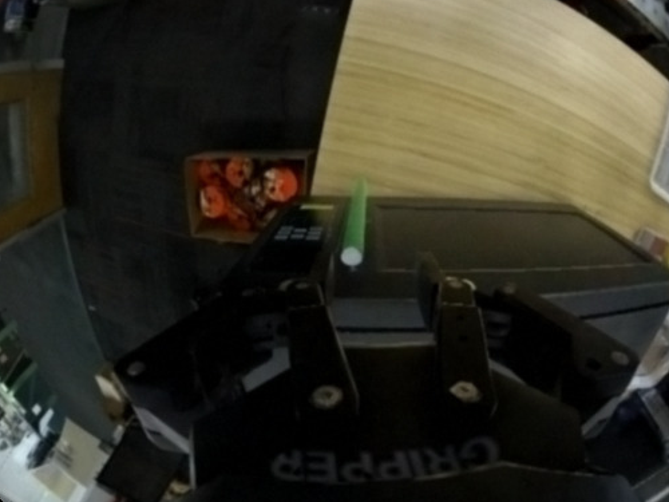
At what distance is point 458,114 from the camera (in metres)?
0.357

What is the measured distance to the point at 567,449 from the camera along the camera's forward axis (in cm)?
3.7

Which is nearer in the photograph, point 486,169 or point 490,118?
point 490,118

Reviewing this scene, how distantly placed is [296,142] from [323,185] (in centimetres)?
92.5

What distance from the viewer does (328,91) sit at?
114.8 cm

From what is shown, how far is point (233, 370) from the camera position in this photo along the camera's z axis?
9.6cm

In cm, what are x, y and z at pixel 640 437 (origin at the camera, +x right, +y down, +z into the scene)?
(95.1, 63.2, 50.1)

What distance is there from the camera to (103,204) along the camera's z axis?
149.6cm

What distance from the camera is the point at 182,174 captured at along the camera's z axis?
1371 mm

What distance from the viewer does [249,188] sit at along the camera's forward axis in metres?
1.236

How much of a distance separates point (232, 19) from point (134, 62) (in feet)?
1.897

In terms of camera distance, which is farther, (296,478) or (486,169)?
(486,169)

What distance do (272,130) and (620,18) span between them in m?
1.876

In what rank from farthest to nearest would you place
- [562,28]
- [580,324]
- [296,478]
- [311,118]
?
[311,118]
[562,28]
[580,324]
[296,478]

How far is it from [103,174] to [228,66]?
99.2cm

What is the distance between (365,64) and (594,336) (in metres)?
0.388

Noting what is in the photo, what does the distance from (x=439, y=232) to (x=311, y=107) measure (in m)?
1.079

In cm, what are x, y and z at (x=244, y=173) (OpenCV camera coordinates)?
(-38.0, -31.7, 122.1)

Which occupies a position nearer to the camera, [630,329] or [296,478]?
[296,478]

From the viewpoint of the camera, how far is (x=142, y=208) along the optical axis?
147.7 cm

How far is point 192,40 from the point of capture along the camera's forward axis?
1074 mm

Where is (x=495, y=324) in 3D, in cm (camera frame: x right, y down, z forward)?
(5.6, 2.7, 9.6)

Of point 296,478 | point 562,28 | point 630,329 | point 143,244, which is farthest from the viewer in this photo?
point 143,244
